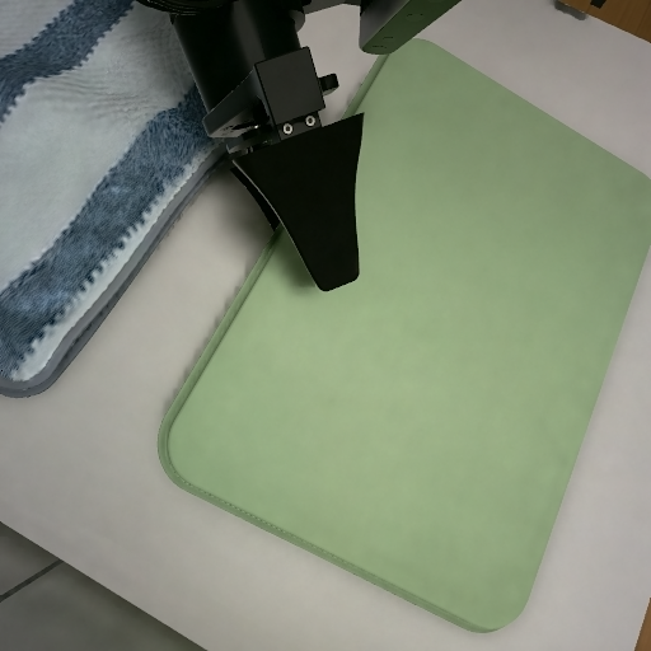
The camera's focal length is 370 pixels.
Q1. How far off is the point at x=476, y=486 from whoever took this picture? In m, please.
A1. 0.238 m

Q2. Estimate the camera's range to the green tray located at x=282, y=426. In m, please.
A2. 0.225 m

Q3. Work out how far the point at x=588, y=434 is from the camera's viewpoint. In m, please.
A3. 0.273 m

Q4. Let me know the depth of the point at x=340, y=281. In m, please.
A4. 0.185 m

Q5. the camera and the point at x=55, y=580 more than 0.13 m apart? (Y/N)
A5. Y

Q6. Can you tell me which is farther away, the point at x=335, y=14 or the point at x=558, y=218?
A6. the point at x=335, y=14

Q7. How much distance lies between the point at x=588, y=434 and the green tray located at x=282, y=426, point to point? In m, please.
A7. 0.227 m

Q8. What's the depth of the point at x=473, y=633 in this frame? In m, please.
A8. 0.244 m

